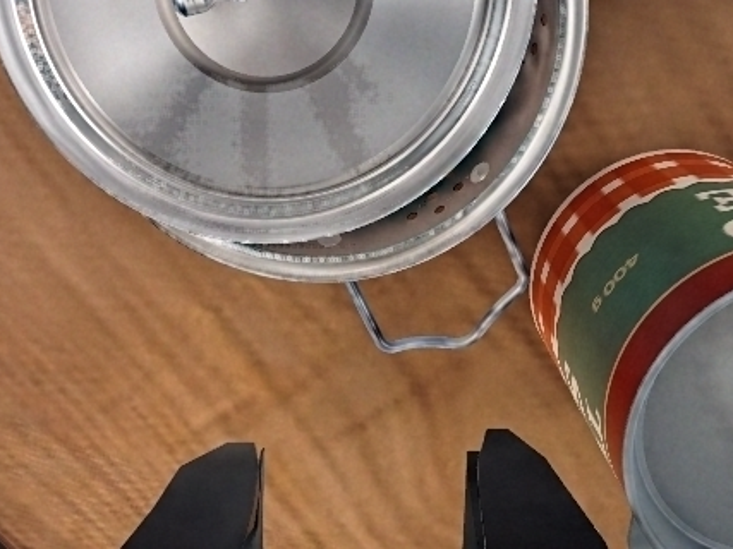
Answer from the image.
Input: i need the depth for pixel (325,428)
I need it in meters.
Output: In camera coordinates, pixel (325,428) has a depth of 0.262m.
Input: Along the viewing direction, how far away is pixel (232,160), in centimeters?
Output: Relative to the camera, pixel (232,160) sits at a depth of 19.7cm.
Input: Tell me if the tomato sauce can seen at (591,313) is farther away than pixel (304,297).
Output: Nope.
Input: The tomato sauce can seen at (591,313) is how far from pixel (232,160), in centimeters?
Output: As the crow flies, pixel (232,160) to the tomato sauce can seen at (591,313) is 7.6cm.
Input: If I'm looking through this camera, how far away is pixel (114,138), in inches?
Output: The estimated depth of pixel (114,138) from the camera is 7.7in.
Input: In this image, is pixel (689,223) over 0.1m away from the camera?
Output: Yep.
